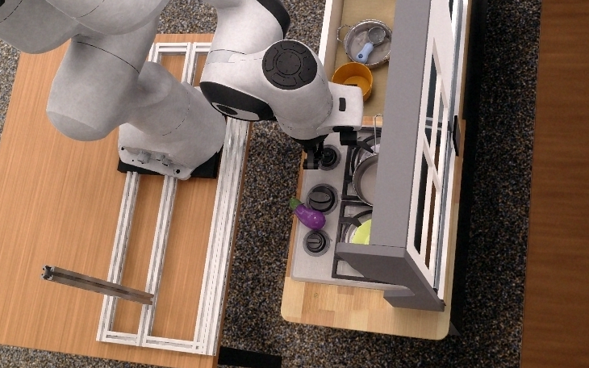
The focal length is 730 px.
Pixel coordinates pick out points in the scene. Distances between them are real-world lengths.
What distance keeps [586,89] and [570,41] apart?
82mm

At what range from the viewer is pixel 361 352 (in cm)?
175.2

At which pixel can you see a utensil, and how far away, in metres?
(375,34), 1.477 metres

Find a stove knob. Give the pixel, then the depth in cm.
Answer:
(327, 198), 128.2 cm

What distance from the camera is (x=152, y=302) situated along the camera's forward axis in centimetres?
133.5

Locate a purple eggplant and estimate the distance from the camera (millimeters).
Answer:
(317, 219), 1264 millimeters

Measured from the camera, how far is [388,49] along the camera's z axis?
4.816 ft

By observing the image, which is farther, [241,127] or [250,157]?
[250,157]

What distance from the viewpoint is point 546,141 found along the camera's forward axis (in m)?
1.094

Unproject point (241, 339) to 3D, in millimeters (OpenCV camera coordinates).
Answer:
(-133, 392, 1840)

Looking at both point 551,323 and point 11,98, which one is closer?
point 551,323

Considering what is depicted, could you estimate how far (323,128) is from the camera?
1.064 meters

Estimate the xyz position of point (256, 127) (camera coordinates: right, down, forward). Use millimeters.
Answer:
(-105, -153, 1988)

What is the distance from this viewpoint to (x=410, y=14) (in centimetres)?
79.4

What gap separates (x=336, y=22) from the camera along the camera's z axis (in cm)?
148.1

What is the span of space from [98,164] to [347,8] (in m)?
0.602

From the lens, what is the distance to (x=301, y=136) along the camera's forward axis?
1.083m

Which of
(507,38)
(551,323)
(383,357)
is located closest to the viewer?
(551,323)

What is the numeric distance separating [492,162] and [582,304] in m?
0.805

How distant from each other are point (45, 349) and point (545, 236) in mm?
932
